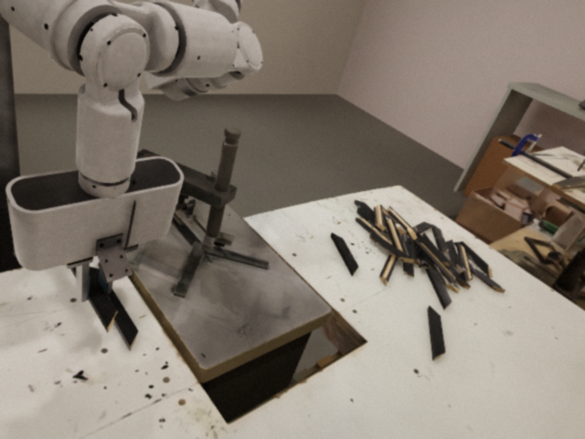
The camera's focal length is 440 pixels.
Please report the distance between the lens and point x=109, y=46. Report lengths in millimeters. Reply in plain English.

Roughly 319 mm.

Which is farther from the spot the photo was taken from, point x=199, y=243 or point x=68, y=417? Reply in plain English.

My answer is point x=199, y=243.

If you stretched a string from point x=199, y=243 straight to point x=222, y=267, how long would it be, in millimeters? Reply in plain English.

I get 64 mm.

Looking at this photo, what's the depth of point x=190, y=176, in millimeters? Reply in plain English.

675 mm, roughly.

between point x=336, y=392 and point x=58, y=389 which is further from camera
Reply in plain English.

Point x=336, y=392, I'd say.

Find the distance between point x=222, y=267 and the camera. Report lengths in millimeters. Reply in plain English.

It's roughly 735 mm from the lens.

